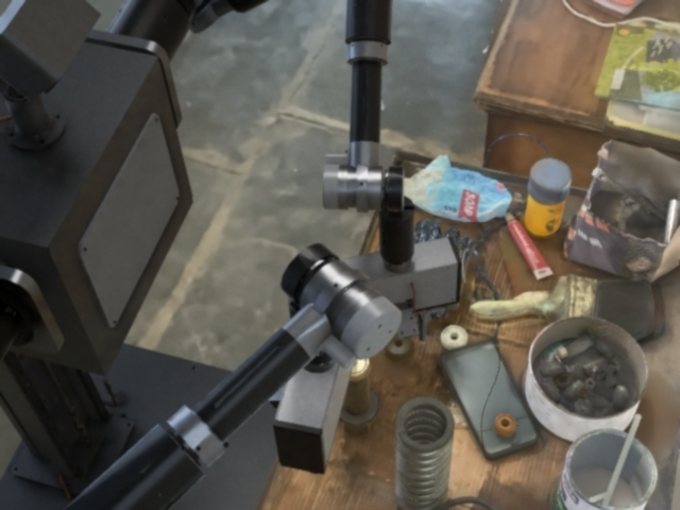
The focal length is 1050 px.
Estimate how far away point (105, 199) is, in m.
1.220
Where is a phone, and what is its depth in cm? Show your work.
Position in the image: (491, 387)
Edge pixels: (463, 345), (514, 454)
Apparent size = sqrt((514 - 463)^2 + (454 - 345)^2) = 120 px
Real size ≈ 16.7 cm
Depth = focal length * real size / apparent size = 1050 * 16.7 / 120 = 146.1 cm
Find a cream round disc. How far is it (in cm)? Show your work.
Position in the image: (463, 335)
Edge pixels: (441, 337), (467, 337)
Apparent size = 467 - 441 = 26 px
Real size ≈ 3.5 cm
Depth = focal length * real size / apparent size = 1050 * 3.5 / 26 = 141.3 cm
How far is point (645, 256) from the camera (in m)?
1.426
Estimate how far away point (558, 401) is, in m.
1.350
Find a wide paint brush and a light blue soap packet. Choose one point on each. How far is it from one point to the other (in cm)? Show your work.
Wide paint brush: at (629, 306), depth ≈ 145.0 cm
Light blue soap packet: at (487, 193), depth ≈ 154.3 cm
Gap across the image ≈ 24.3 cm
Depth gap = 154.3 - 145.0 = 9.3 cm
Total distance = sqrt(gap across the image^2 + depth gap^2) = sqrt(24.3^2 + 9.3^2) = 26.0 cm
